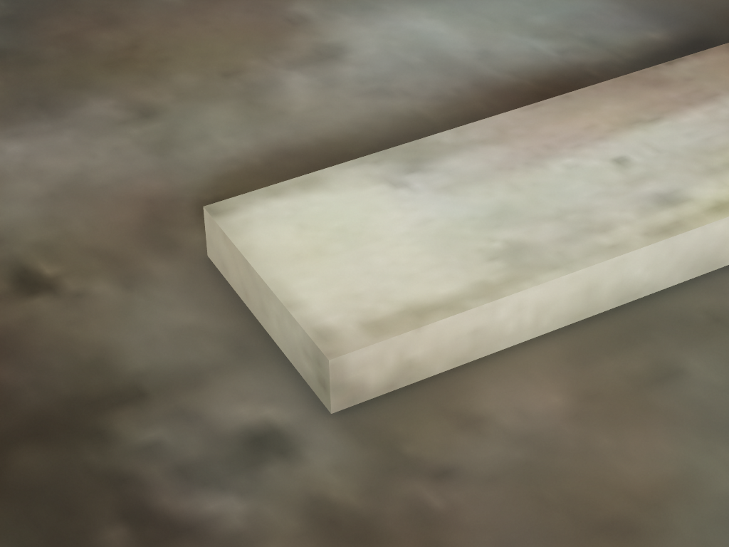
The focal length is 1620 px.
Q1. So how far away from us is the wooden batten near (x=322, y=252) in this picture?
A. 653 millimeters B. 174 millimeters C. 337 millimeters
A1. C

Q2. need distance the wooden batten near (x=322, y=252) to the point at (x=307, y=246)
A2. 4 millimeters

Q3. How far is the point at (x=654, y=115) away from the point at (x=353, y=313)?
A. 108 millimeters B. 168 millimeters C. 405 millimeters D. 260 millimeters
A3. A

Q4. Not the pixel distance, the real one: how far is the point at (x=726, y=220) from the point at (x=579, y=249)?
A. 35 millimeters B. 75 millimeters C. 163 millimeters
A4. A

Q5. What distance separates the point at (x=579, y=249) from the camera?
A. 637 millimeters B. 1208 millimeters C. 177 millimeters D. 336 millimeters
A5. D

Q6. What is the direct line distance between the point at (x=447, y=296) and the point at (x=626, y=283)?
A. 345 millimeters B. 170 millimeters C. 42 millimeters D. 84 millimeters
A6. C

